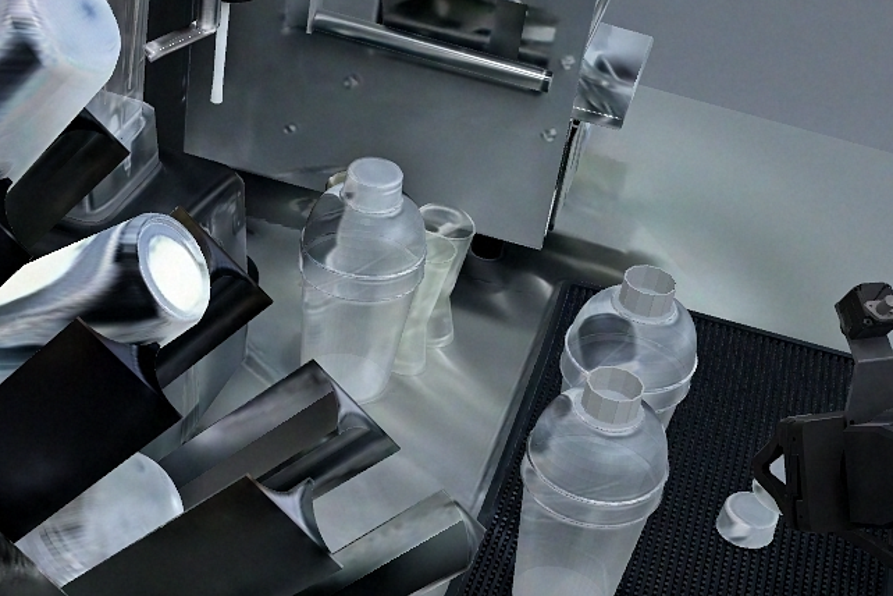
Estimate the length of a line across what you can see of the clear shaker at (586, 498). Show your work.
Physical size ≈ 8.8 cm
Edges: (520, 466), (643, 526)
Apparent size = sqrt((643 - 520)^2 + (526 - 466)^2) = 137 px
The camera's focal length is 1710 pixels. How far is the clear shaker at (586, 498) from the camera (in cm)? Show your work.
Distance from the camera = focal length * physical size / apparent size = 1710 * 8.8 / 137 = 109.8 cm
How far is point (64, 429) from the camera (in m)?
0.875
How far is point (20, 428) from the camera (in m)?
0.884
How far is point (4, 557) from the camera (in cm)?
94.8
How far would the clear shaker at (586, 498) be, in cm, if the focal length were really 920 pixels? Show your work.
Distance from the camera = focal length * physical size / apparent size = 920 * 8.8 / 137 = 59.1 cm
